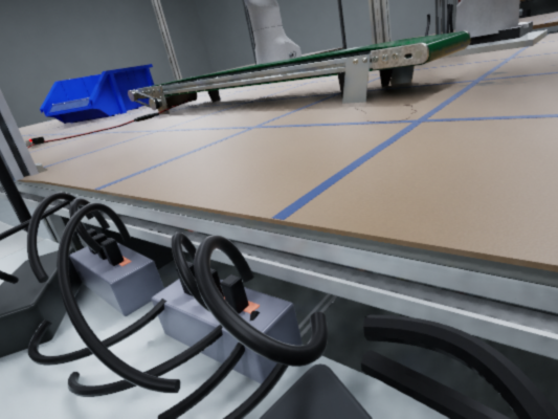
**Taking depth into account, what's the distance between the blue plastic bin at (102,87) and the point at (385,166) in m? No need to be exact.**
They're about 1.13 meters apart.

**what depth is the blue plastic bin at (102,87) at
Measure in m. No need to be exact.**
1.16 meters or so.

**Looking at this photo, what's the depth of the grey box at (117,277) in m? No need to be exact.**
Depth: 0.30 meters.

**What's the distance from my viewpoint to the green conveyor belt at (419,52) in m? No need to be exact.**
Roughly 0.47 meters from the viewpoint.

